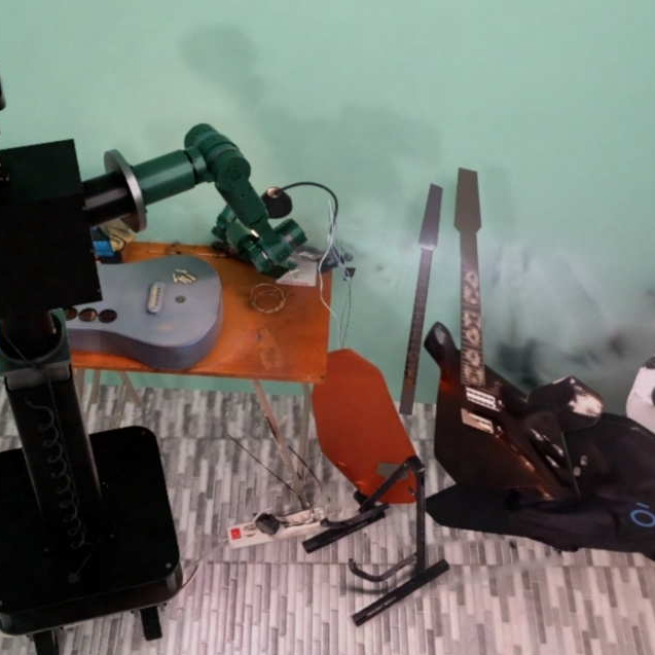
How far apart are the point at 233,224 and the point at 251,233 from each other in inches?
3.37

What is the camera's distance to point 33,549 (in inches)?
112.99

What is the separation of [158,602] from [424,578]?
2.468 feet

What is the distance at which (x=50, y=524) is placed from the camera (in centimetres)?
279.9

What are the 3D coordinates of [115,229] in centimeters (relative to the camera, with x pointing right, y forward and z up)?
(-56.0, 307.1, 25.8)

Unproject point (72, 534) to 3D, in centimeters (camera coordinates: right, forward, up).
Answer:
(-59.6, 274.9, -48.2)

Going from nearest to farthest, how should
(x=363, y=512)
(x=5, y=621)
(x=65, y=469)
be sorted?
(x=65, y=469) < (x=5, y=621) < (x=363, y=512)

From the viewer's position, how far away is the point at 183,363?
9.472ft

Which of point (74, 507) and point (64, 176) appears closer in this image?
point (64, 176)

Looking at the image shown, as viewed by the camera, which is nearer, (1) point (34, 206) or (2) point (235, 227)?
(1) point (34, 206)

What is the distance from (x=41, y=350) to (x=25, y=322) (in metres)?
0.086

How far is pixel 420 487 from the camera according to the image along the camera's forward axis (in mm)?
3063

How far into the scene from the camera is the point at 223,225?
2.799m

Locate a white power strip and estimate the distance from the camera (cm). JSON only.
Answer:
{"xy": [248, 537], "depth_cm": 330.1}

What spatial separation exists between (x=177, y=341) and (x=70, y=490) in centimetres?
43.9

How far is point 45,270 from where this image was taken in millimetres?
2193

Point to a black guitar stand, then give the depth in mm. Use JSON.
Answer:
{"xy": [338, 529], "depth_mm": 3336}

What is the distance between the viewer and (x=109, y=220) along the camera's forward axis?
220.2 centimetres

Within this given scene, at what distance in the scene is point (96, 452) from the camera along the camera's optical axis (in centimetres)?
306.5
